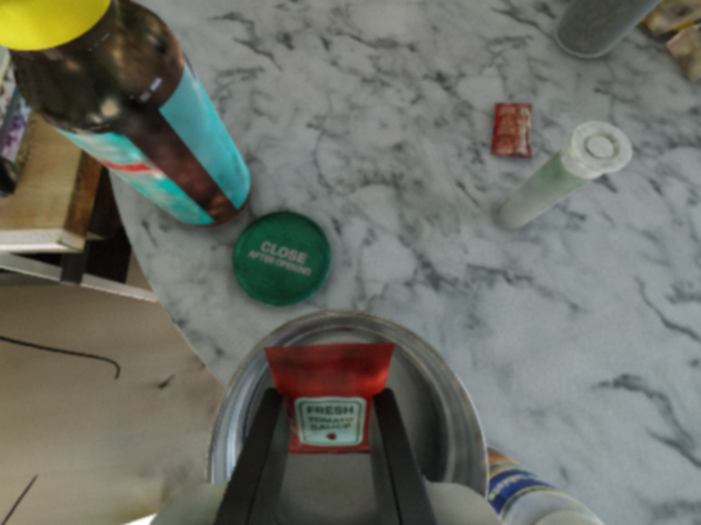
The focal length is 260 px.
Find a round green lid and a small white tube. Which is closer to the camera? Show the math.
Round green lid: at (285, 254), depth ≈ 22.9 cm
Small white tube: at (550, 180), depth ≈ 17.7 cm
Compare the depths: 17.7 < 22.9
Closer: small white tube
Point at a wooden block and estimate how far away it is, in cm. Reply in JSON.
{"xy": [697, 0], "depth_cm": 27.3}
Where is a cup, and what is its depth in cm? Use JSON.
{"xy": [591, 30], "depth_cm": 25.7}
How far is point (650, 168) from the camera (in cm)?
24.7
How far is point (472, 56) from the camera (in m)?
0.284
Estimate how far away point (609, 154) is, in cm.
15.4
